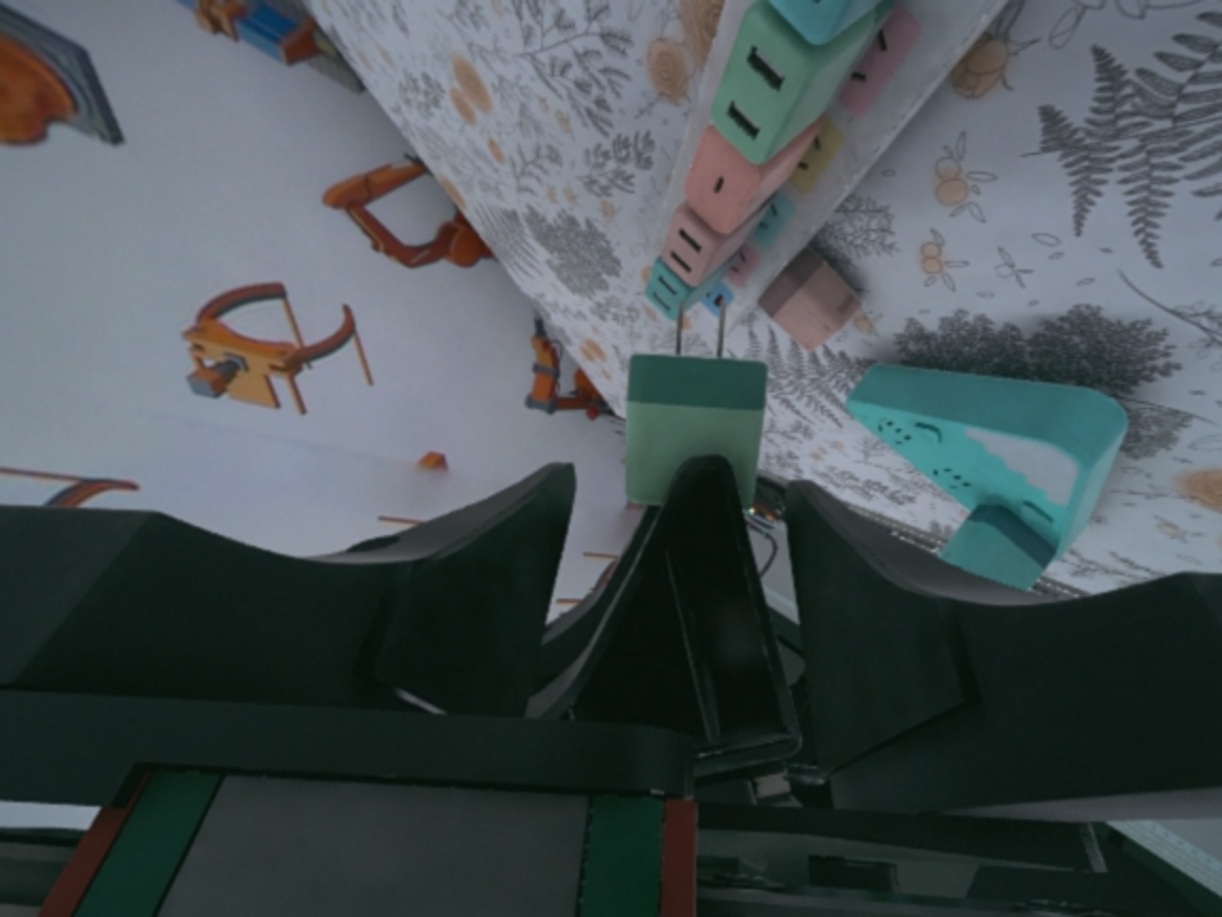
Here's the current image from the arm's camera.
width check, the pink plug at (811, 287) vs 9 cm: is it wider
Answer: No.
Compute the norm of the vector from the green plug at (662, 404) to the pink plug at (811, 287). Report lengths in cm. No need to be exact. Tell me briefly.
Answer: Straight line: 17 cm.
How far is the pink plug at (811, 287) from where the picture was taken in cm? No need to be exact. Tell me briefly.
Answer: Looks like 27 cm.
